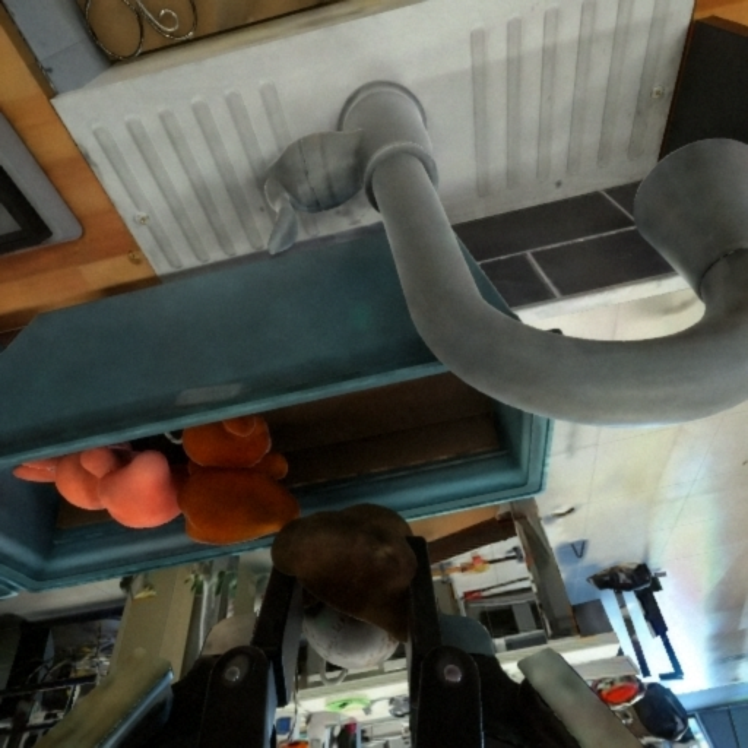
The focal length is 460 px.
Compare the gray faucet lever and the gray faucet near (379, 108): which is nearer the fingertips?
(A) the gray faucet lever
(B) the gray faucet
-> A
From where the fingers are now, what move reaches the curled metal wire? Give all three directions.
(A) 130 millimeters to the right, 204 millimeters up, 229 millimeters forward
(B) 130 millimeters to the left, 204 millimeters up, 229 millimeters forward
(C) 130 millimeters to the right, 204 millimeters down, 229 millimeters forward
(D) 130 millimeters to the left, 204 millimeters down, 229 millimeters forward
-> B
